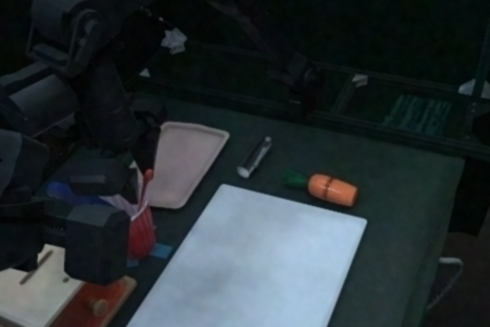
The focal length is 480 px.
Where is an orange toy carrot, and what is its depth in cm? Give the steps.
Pixel: (343, 196)
Edge pixels: (283, 173), (355, 197)
Apparent span = sqrt((355 - 283)^2 + (197 - 173)^2) = 76 px
Real span ≈ 14.3 cm
Depth = focal length * real span / apparent span = 480 * 14.3 / 76 = 90.3 cm
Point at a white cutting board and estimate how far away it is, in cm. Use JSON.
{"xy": [264, 261], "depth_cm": 77.8}
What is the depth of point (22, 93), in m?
0.502
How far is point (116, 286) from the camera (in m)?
0.720
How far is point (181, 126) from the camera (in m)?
1.010
